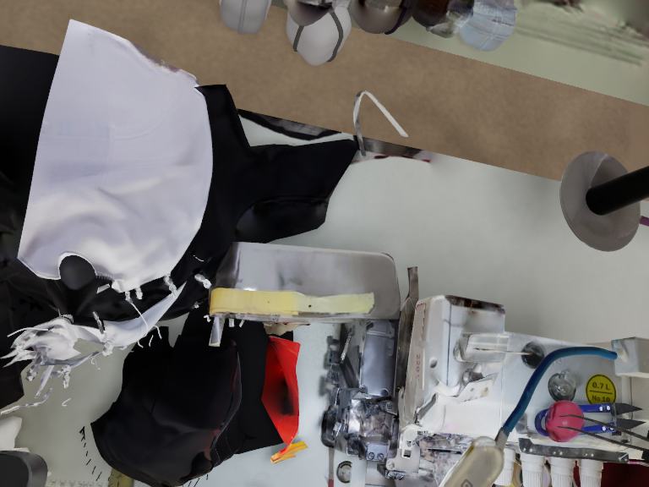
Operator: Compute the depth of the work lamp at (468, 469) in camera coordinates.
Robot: About 42.3 cm.
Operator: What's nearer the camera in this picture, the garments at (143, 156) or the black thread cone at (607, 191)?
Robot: The garments.
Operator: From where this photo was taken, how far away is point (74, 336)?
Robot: About 47.9 cm.
